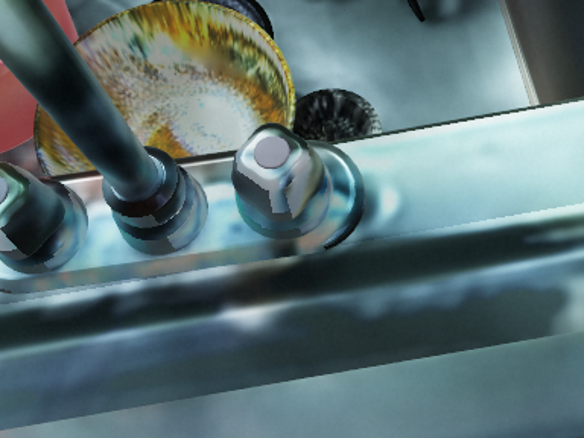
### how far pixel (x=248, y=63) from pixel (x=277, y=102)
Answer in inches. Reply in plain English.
Somewhere around 1.6 inches.

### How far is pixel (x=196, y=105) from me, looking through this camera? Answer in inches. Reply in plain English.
I'd say 21.2 inches.

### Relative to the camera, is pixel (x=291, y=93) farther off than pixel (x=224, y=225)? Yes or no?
Yes.

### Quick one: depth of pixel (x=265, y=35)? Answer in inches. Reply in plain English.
The depth is 19.2 inches.

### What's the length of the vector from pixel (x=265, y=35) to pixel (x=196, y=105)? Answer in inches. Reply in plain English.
That's roughly 3.2 inches.

